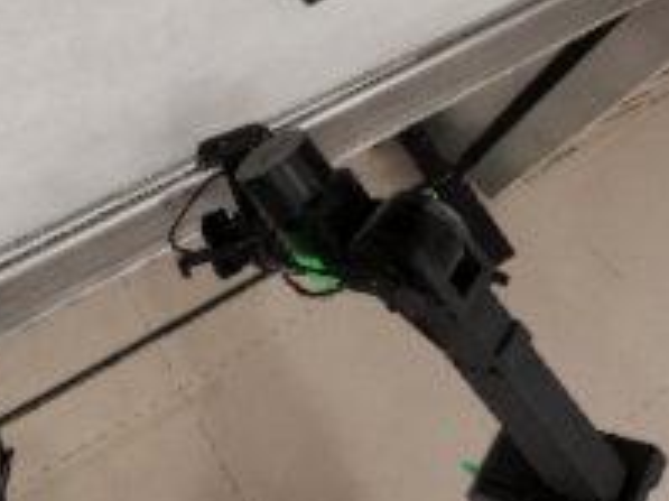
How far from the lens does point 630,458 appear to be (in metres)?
0.525

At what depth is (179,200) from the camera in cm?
65.7

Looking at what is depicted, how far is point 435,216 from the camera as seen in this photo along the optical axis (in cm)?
40.9

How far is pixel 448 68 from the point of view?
32.64 inches

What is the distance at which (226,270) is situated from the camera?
529 millimetres

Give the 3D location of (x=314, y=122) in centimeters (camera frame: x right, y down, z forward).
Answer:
(-3.1, -15.9, 74.0)

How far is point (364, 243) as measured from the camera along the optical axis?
16.02 inches

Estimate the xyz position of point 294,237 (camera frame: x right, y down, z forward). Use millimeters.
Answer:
(-34, -12, 442)

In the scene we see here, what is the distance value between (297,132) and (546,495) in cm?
31.9

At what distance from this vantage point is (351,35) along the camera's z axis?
0.611 metres

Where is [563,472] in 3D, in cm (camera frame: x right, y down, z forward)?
(13.9, 14.2, 50.1)

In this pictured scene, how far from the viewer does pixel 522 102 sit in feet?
4.830

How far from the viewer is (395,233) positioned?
0.399m
